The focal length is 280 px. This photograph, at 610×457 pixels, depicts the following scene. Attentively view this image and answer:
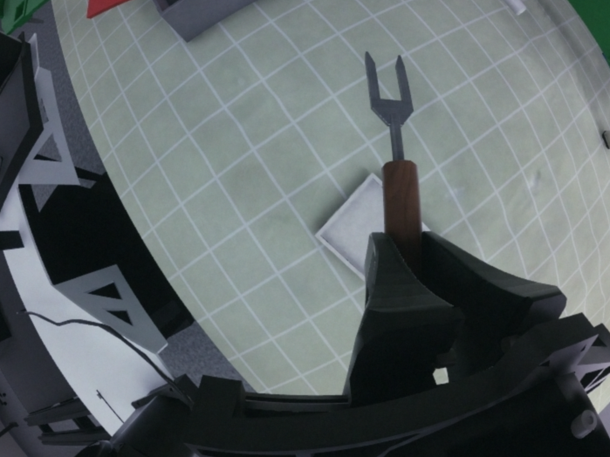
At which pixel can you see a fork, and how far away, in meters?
[395, 227], 0.118 meters

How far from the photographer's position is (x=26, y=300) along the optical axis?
0.887ft

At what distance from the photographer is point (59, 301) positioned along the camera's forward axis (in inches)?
10.21

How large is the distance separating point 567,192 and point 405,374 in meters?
0.287

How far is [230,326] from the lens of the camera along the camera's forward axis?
0.229 meters

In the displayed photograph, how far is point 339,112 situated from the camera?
7.94 inches

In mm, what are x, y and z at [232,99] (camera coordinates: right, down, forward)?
(-60, -107, 207)

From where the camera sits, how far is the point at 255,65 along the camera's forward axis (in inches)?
7.94

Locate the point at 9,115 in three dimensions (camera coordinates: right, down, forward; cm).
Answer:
(-43.9, -16.5, 21.0)

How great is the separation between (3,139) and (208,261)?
0.403m

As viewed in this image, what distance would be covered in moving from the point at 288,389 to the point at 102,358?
0.249 m

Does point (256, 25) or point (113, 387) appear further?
point (113, 387)

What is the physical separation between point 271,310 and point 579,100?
15.90 inches

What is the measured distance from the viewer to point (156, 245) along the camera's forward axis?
0.226 metres

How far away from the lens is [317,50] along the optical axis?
0.196m

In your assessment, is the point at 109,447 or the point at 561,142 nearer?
the point at 109,447

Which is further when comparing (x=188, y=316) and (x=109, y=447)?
(x=188, y=316)

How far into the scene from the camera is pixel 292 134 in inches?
8.14
